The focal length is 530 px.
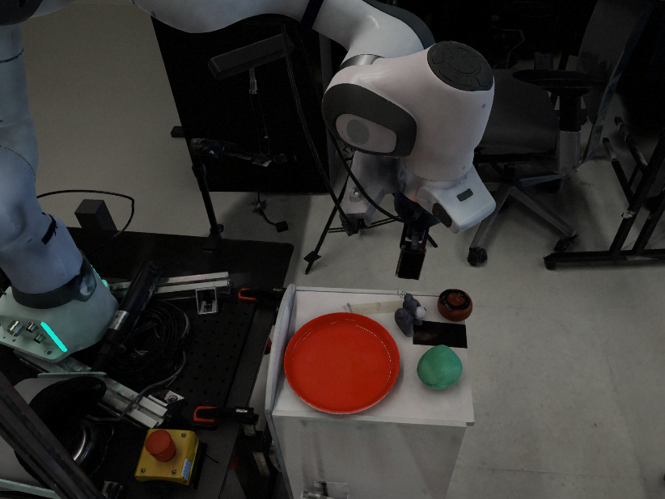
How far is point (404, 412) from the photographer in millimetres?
783

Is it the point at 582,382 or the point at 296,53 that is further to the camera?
the point at 296,53

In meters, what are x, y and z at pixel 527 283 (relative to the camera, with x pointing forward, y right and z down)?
(2.015, 0.754, 0.131)

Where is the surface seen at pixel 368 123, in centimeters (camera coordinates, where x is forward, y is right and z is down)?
(55.0, 3.8, -13.2)

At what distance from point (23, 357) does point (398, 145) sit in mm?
798

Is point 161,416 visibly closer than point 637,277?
Yes

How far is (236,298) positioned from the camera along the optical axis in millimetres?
1083

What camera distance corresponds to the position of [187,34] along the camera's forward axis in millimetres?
1977

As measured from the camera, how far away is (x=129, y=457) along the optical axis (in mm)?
869

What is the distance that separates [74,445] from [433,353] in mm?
577

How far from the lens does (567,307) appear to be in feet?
6.312

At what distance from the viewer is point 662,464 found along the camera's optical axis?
1507mm

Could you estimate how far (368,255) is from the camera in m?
2.160

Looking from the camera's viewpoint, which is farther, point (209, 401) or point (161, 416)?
point (209, 401)

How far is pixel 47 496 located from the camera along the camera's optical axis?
0.735m

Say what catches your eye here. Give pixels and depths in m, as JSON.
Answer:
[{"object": "yellow stop box", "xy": [182, 450], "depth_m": 0.811}, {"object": "green rounded toy", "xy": [442, 358], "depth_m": 0.776}, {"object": "brown toy doughnut", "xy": [449, 300], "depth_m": 0.898}]

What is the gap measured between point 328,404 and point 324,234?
1298 millimetres

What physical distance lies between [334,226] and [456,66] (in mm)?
1794
